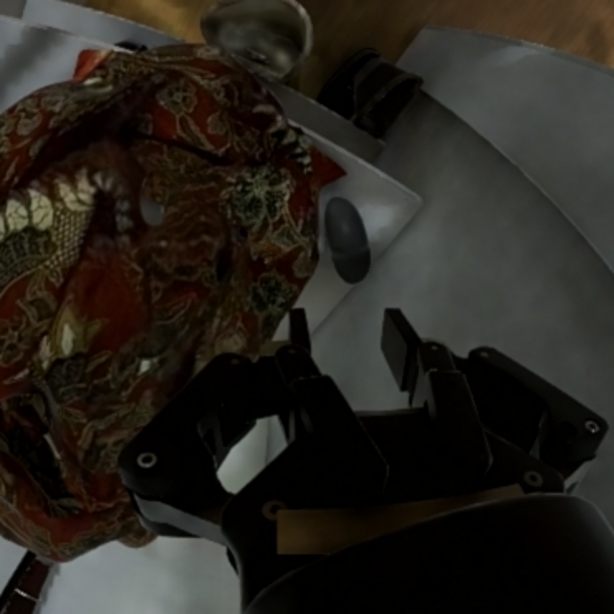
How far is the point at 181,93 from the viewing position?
315 mm

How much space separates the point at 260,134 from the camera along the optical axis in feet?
1.128

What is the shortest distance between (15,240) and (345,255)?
0.315m

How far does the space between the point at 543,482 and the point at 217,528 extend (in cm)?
7.7

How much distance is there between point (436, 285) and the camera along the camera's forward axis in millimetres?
339

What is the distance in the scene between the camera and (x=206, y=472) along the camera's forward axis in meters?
0.074

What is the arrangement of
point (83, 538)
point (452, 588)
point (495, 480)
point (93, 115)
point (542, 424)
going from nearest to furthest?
point (452, 588)
point (495, 480)
point (542, 424)
point (83, 538)
point (93, 115)

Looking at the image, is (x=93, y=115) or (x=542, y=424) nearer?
(x=542, y=424)

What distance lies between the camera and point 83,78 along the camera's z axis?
28.2cm

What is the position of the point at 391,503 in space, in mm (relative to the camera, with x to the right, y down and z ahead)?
(18, 41, 70)

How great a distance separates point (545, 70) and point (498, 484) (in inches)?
14.31

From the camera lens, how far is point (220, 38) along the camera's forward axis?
442 millimetres

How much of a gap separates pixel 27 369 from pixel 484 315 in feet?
1.119

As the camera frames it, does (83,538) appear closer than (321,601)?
No

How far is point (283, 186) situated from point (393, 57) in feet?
1.697

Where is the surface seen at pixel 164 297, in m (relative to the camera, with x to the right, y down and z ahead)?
(-0.105, -0.007, 0.264)

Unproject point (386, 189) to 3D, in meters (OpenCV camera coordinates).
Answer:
(0.089, -0.131, 0.399)

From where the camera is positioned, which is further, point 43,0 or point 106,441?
point 43,0

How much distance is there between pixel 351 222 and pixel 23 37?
42.6cm

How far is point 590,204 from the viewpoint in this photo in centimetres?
18.8

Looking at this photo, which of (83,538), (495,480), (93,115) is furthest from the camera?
(93,115)

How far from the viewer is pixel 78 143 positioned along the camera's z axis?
9.85 inches

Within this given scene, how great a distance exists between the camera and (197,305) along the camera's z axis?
285 millimetres
